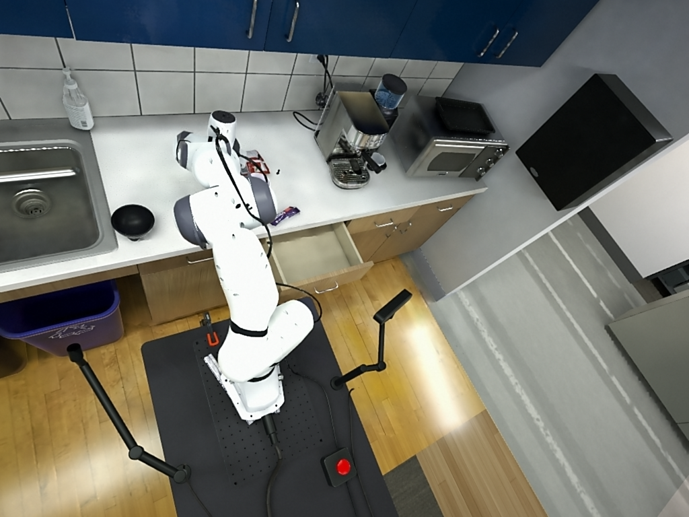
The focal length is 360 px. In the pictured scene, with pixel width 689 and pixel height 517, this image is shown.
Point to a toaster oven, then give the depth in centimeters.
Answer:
(436, 143), 163.1 centimeters

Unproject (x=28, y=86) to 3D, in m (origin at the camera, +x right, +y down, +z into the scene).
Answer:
(-1.034, -0.562, 1.186)

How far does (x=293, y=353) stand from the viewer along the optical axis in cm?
127.9

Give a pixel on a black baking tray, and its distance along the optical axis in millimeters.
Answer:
(461, 118), 1765 millimeters

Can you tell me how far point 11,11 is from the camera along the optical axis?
2.332 ft

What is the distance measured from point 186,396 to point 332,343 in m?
1.161

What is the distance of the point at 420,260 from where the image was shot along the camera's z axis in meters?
2.668

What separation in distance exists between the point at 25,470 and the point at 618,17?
295.3 cm

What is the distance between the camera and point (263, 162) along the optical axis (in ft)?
4.988

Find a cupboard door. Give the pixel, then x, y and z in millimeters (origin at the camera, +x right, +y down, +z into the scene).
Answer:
[537,17], at (715, -892, 1345)

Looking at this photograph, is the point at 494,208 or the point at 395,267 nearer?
the point at 494,208

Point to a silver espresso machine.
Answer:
[352, 113]

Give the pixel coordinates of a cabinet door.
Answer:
(190, 297)

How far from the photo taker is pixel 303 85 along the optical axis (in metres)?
1.658

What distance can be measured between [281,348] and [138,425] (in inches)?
50.25

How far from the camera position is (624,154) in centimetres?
133.5

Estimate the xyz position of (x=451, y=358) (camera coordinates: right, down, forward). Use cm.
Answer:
(71.9, 67.4, 244.4)

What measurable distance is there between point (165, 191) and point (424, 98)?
4.055 ft

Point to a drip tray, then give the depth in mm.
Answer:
(340, 171), 1635 mm

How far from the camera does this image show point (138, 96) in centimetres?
137.5

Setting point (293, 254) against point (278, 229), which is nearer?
point (278, 229)

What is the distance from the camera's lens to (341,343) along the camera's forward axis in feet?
7.278
